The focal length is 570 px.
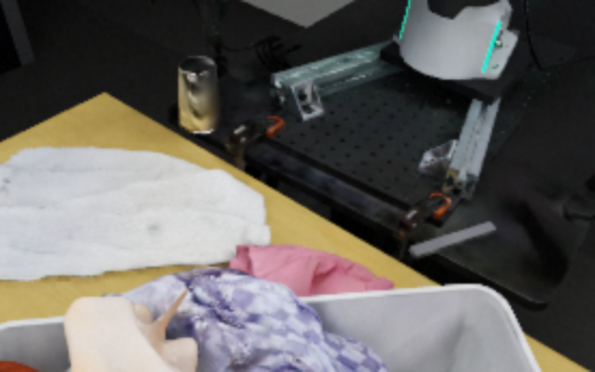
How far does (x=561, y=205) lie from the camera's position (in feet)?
2.50

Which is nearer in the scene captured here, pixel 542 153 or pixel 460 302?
pixel 460 302

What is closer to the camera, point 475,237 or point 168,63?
point 475,237

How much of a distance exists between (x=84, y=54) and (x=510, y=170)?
2089 mm

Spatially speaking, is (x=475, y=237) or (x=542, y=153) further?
(x=542, y=153)

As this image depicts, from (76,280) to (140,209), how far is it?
4.65 inches

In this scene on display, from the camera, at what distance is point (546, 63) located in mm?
1047

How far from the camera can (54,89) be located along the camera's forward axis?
88.85 inches

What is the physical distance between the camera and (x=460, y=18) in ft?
2.71

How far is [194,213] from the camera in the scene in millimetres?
694

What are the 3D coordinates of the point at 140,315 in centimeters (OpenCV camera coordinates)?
(-10.4, 8.8, 37.3)

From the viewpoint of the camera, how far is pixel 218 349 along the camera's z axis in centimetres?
37.4

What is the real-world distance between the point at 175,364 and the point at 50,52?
7.847 feet

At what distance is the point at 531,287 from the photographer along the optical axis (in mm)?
645

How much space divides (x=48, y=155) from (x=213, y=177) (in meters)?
0.22

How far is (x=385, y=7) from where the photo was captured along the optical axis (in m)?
1.22

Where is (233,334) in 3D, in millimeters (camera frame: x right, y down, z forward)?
(-43, 101, 372)
